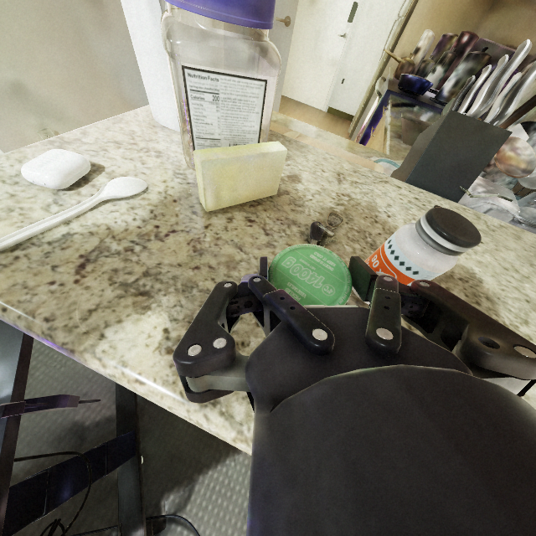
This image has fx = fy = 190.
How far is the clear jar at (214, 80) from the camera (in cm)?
21.2
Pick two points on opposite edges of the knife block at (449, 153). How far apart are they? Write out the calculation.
True size ≈ 16.5 cm
Opposite edges: (422, 132), (478, 175)
Apparent size = √((478 - 422)² + (175 - 132)²) = 71 px
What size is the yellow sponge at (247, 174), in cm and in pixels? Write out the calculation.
True size ≈ 11.7 cm
Opposite edges: (196, 181), (282, 170)
Apparent size = √((282 - 196)² + (181 - 170)²) = 87 px
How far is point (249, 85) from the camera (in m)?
0.215
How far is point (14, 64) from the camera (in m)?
0.893
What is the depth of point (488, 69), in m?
0.380
